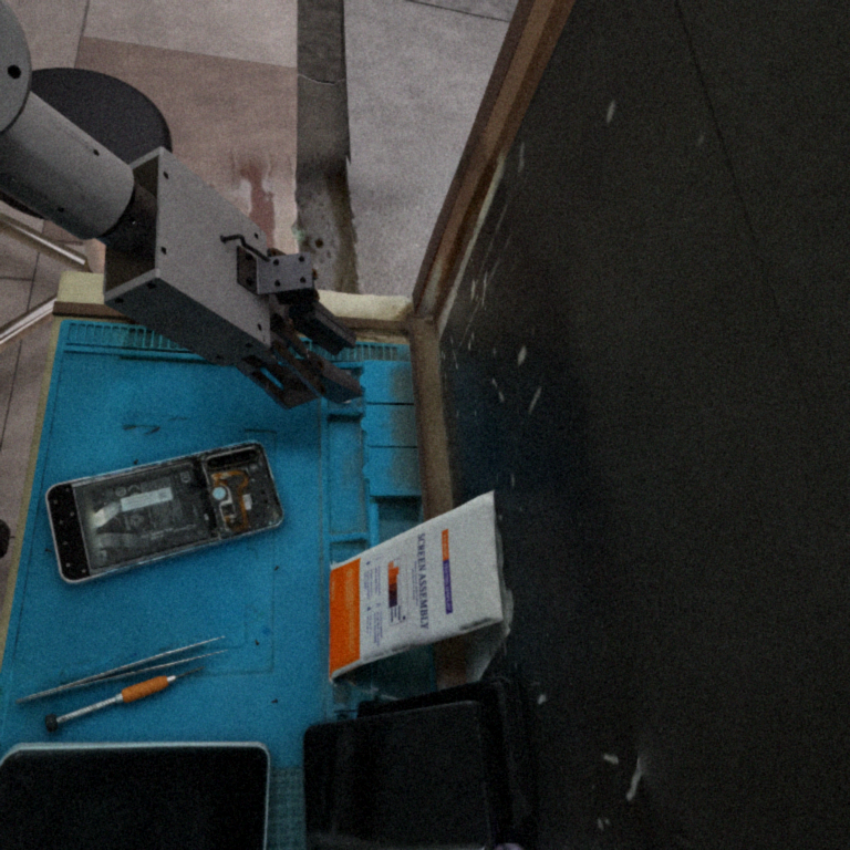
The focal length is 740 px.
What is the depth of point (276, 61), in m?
2.047
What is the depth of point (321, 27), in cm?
219.1
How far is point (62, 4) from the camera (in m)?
1.955
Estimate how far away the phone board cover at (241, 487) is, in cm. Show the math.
True span ~ 4.7 cm
Edges: (210, 496), (272, 479)
Span in pixels = sqrt((272 - 210)**2 + (496 - 479)**2) = 64 px
Distance = focal length * true span / span in pixels = 740 * 4.7 / 64 = 54.3 cm
